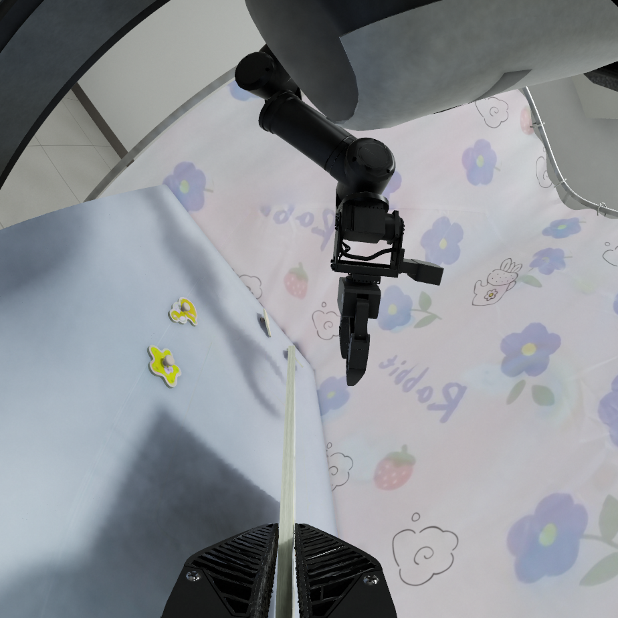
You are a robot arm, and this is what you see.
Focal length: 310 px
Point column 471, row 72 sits 10.2 centimetres from the camera.
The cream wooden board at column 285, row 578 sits 8.1 centimetres from the camera.
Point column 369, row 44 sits 9.5 centimetres from the camera.
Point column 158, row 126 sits 57.1 centimetres from the camera.
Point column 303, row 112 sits 41.2 centimetres from the camera.
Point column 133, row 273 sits 34.2 centimetres from the camera.
